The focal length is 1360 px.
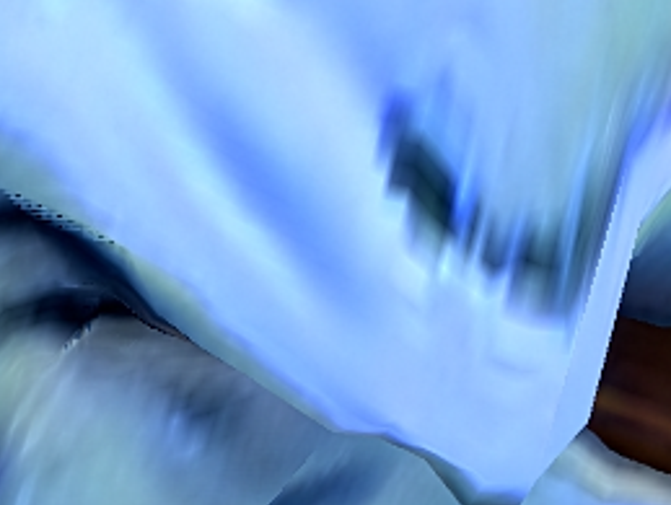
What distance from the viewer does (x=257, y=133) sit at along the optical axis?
0.229 meters

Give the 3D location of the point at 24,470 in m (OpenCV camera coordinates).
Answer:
(-0.053, 0.037, 0.229)

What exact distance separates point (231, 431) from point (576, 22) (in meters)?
0.103

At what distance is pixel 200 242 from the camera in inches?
8.83

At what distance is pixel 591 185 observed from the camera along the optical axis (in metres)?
0.250

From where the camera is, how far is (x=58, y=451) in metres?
0.235

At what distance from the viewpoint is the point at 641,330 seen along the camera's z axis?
33.3cm

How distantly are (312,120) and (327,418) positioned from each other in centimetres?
5.1

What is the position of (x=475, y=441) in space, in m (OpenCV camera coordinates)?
(0.023, 0.031, 0.220)

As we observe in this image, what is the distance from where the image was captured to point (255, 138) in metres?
0.229

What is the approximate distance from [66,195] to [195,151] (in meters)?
0.023

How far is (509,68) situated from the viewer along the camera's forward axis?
0.251 meters

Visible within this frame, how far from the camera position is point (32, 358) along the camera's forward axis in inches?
9.17

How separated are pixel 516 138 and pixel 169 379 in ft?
0.255

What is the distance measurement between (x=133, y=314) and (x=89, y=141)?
3.8 cm

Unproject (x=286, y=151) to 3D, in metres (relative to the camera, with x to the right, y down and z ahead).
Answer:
(-0.008, -0.017, 0.229)

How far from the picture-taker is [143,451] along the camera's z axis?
0.807 feet
